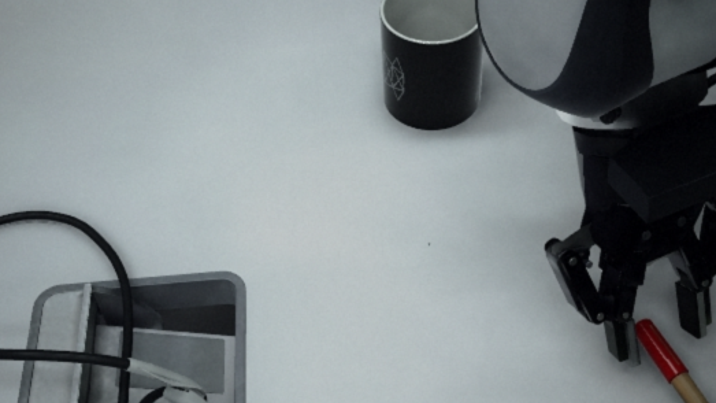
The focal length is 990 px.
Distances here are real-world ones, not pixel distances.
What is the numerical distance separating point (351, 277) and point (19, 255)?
10.18 inches

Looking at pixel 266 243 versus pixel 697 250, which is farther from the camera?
pixel 266 243

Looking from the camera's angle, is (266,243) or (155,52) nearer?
(266,243)

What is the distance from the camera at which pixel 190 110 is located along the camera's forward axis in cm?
85.5

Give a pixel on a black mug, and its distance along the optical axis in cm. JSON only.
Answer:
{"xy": [441, 70], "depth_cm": 77.2}

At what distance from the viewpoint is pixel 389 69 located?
31.37 inches

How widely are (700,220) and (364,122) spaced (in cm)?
27.9

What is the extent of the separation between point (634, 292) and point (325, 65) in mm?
371

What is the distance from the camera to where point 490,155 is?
31.69 inches

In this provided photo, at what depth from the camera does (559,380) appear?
673 millimetres

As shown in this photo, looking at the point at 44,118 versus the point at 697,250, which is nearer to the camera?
the point at 697,250

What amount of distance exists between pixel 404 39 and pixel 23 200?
13.07 inches

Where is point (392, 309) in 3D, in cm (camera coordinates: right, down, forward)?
(2.5, 7.8, 71.6)

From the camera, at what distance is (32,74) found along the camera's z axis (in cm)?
89.4

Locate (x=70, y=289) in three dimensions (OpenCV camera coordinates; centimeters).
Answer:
(-21.5, 6.6, 73.9)

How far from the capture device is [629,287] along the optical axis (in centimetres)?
62.7

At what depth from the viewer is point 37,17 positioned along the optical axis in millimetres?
945

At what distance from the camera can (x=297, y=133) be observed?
2.727 ft
